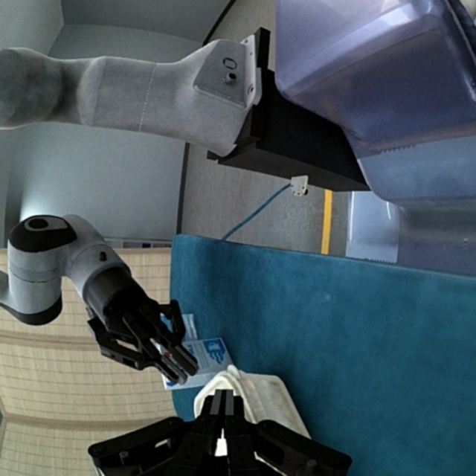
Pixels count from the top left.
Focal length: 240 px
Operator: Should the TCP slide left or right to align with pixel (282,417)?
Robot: Easy: right.
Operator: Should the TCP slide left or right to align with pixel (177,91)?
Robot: Easy: left.
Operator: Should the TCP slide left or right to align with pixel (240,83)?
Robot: Easy: right.
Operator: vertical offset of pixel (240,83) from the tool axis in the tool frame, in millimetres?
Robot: Move the gripper 355 mm up.
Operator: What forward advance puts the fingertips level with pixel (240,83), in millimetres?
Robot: 104 mm along the approach axis.
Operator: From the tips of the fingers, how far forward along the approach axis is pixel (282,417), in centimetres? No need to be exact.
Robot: About 3 cm along the axis.
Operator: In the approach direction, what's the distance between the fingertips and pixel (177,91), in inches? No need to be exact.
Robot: 3 in.
